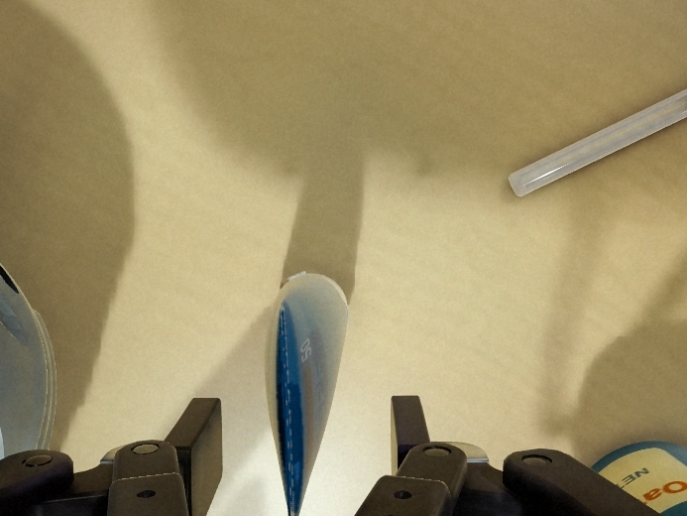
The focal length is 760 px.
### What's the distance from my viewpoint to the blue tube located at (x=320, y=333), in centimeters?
20.4cm

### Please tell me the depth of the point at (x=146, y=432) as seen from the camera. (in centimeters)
32.2cm

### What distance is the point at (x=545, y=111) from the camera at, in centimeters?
30.4cm

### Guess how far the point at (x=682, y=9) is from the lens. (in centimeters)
29.8cm

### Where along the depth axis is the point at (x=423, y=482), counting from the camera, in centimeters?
12.5cm

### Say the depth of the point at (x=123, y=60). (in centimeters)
30.2cm

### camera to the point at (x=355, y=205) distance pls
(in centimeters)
30.9cm

